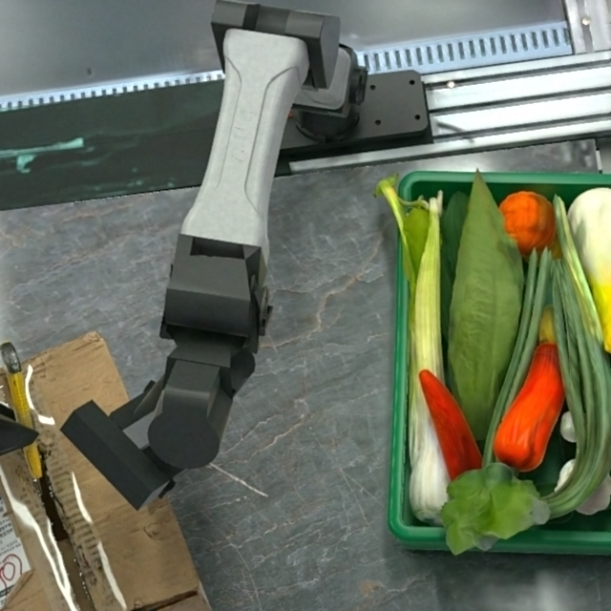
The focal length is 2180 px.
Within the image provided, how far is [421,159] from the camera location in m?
2.19

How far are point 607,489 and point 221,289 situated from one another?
0.48m

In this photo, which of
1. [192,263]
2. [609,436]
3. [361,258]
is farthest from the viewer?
[361,258]

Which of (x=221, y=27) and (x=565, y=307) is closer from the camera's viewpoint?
(x=221, y=27)

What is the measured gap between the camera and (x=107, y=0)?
89.82 inches

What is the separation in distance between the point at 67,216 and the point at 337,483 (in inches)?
15.48

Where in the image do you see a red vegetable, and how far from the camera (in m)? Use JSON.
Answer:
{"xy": [439, 408], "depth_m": 1.992}

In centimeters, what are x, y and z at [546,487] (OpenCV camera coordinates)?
(22.4, 16.9, 201.8)

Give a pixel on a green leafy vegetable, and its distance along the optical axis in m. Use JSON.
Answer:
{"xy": [493, 498], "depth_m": 1.928}

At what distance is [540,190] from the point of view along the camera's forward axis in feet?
6.96

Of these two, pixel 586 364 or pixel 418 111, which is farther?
pixel 418 111

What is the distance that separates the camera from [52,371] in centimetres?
192.8

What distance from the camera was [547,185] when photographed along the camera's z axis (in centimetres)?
210.7

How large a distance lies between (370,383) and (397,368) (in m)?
0.07

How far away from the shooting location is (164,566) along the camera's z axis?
73.07 inches

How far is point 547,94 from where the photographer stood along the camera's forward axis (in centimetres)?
221.1

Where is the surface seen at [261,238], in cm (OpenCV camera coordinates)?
(-3.4, -5.2, 168.7)

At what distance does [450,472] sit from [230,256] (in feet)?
1.29

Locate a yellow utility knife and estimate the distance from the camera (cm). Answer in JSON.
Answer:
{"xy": [18, 389], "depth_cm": 180.8}

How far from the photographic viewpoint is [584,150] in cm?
218.5
